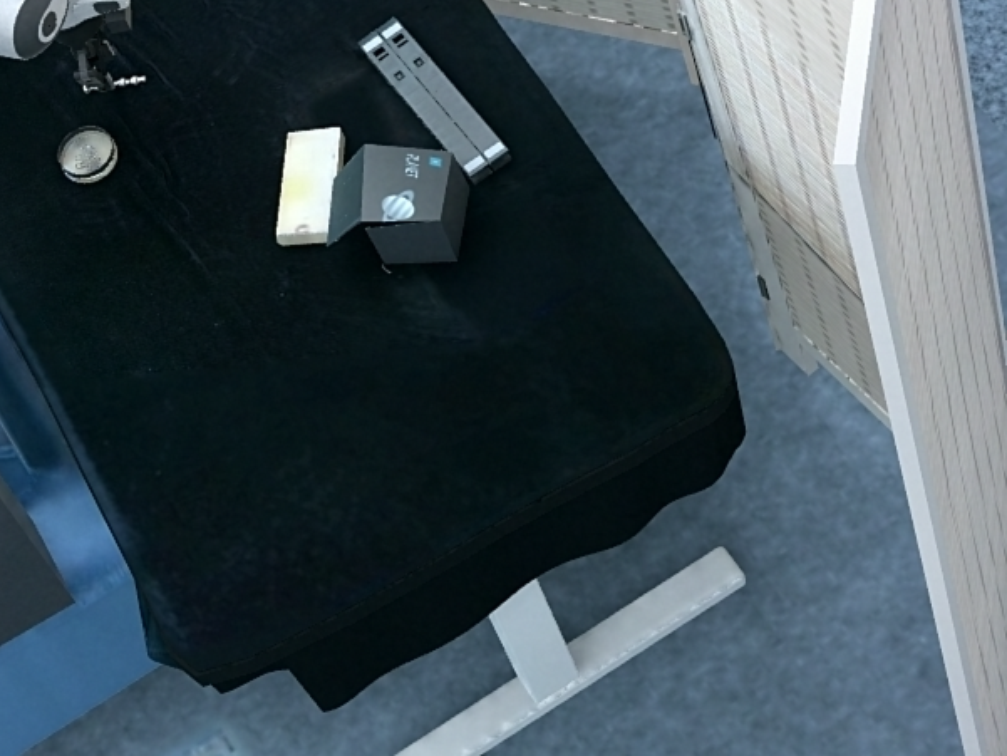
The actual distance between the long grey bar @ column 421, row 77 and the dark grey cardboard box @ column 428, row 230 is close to 0.3 metres.
